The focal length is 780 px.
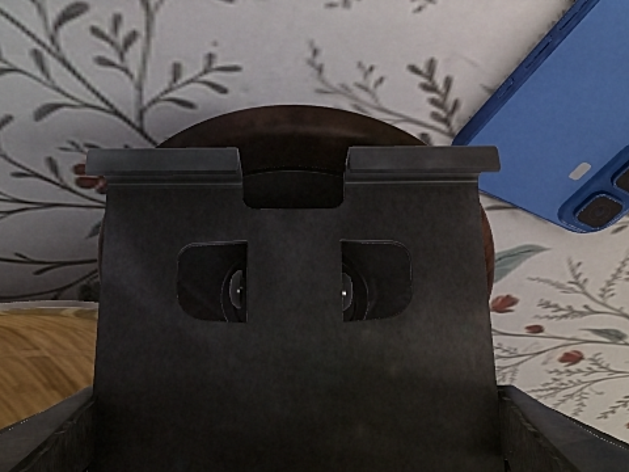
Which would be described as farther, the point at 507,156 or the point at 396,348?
the point at 507,156

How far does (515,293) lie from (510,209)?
48mm

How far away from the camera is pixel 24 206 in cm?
25.8

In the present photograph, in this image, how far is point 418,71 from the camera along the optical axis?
0.233 m

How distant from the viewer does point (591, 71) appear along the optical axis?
22.7 centimetres

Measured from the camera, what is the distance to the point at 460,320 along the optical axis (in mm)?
136

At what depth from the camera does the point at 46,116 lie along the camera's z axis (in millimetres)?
233

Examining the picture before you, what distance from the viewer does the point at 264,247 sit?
0.139 metres

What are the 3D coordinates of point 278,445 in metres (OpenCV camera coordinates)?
(-0.006, 0.034, 0.128)

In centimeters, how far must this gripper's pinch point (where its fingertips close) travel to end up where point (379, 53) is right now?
12.5

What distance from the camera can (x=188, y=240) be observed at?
13.9 cm

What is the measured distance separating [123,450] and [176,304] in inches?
1.01

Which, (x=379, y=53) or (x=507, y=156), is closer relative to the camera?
(x=379, y=53)

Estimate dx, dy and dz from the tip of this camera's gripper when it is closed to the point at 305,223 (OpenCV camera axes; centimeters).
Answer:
(0.2, -3.6, 0.0)

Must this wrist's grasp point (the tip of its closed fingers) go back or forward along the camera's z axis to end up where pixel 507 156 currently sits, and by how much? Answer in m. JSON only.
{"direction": "forward", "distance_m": 0.108}

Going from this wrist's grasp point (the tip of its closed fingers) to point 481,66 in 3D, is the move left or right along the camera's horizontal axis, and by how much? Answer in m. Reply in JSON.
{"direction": "right", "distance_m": 0.053}

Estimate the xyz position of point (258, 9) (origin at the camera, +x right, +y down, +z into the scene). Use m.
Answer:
(-0.015, -0.062, 0.214)

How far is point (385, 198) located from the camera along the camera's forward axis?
14.2 cm

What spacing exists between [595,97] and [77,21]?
0.498ft

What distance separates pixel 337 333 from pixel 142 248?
0.038 metres

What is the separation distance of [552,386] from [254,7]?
0.779ft

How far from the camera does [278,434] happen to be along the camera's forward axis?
128 millimetres

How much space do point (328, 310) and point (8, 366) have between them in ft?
0.710

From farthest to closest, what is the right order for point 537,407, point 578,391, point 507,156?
point 578,391 → point 507,156 → point 537,407

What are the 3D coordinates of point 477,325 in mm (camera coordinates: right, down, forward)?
(28, 16, 135)

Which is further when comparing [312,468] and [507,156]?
[507,156]

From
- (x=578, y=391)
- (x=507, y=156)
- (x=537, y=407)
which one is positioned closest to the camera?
(x=537, y=407)
